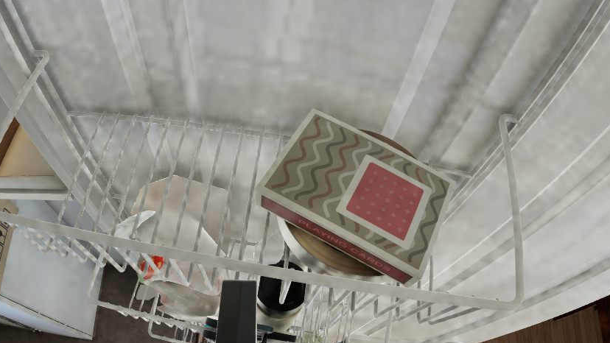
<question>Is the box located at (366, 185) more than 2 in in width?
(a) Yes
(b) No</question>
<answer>(a)</answer>
